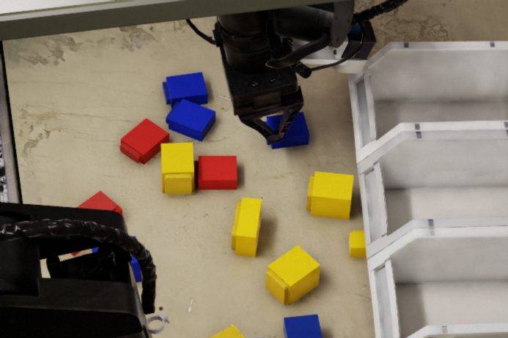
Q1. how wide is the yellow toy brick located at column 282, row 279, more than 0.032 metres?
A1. Yes.

